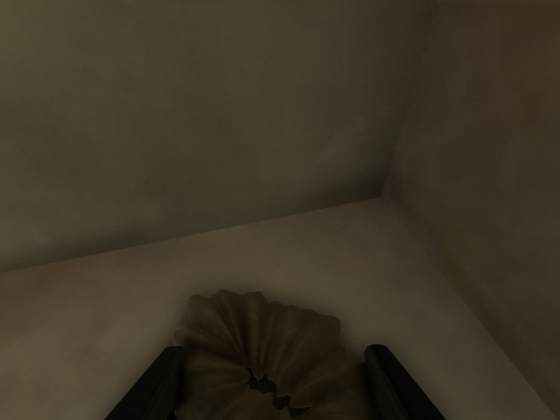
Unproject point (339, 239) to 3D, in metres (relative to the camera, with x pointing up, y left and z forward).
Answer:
(-0.013, -0.026, 0.154)

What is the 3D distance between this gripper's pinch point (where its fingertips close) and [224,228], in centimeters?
7.2

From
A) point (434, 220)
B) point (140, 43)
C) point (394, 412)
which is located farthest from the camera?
point (434, 220)

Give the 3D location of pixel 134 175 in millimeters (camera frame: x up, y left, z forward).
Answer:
(13, 54, 126)

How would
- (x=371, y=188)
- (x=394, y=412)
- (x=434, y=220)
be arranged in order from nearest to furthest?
(x=394, y=412)
(x=434, y=220)
(x=371, y=188)

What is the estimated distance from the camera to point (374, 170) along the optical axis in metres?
0.162

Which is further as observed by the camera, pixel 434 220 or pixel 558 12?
pixel 434 220

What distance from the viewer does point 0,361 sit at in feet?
0.367

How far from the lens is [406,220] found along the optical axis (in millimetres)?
158

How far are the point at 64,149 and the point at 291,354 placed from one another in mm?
97

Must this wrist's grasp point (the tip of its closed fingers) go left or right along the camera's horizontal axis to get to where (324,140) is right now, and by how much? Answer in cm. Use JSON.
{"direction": "right", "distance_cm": 2.0}

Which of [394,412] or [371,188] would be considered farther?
[371,188]

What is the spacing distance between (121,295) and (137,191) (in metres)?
0.040

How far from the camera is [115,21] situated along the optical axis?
93mm

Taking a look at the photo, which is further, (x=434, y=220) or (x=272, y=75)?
(x=434, y=220)

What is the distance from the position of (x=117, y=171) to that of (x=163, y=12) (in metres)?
0.056

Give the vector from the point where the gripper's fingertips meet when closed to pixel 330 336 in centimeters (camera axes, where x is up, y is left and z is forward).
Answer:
(0.6, -1.6, 0.1)

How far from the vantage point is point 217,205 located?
147 mm

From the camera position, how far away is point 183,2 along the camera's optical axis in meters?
0.095

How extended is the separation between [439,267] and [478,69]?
7.4cm

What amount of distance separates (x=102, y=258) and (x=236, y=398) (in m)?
0.089

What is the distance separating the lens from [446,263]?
0.452ft

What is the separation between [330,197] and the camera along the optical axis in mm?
165

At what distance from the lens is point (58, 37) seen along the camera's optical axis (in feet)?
0.299

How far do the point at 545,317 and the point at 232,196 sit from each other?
0.112 meters

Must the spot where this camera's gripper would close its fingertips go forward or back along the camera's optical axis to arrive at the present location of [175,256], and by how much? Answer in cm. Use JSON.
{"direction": "forward", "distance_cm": 4.7}

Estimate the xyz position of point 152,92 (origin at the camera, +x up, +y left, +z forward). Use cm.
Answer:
(3.7, 4.0, 10.8)
